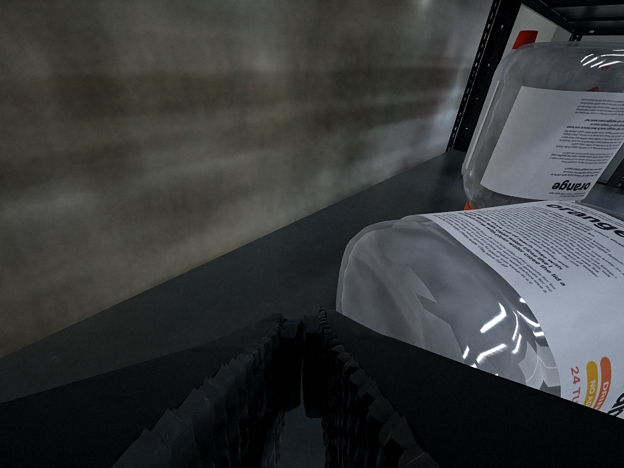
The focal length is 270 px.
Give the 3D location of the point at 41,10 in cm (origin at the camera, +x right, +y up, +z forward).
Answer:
(-38.4, 31.8, 38.2)

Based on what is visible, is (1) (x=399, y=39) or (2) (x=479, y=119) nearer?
(2) (x=479, y=119)

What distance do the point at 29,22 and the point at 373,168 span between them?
104.5cm

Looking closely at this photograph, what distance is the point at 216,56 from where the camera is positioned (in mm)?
562

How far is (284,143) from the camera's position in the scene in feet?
2.577

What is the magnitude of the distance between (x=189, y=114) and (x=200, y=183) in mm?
155

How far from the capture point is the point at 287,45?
2.173 ft

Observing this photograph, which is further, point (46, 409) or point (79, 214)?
point (79, 214)

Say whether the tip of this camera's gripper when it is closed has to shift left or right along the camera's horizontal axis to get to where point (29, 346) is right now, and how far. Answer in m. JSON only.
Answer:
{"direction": "left", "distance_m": 0.235}

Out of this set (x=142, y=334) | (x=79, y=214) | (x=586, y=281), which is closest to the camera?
(x=586, y=281)

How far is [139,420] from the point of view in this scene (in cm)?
1.9

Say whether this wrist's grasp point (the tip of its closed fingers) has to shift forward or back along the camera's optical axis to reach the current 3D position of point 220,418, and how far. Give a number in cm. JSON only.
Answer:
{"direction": "back", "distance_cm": 5.1}

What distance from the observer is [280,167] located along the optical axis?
0.814 m

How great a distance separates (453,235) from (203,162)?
0.622m

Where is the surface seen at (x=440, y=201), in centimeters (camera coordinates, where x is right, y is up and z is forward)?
(23.8, 6.0, 49.7)

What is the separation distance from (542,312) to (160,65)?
647 mm

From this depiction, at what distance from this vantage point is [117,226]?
1.871 ft

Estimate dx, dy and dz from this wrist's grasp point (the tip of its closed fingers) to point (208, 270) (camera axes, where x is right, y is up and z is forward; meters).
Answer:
(-0.118, -0.014, 0.236)

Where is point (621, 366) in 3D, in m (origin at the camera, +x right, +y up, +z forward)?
(0.126, -0.054, 0.110)

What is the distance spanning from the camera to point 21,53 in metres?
0.386

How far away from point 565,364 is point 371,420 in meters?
0.131

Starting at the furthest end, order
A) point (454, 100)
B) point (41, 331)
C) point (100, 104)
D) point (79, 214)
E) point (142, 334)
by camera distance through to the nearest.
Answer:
1. point (454, 100)
2. point (41, 331)
3. point (79, 214)
4. point (100, 104)
5. point (142, 334)

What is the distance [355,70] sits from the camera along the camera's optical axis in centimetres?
85.7

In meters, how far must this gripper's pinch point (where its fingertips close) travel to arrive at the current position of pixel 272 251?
0.275

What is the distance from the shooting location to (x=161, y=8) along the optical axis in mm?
471

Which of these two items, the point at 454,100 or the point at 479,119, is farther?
the point at 454,100

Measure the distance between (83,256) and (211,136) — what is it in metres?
0.367
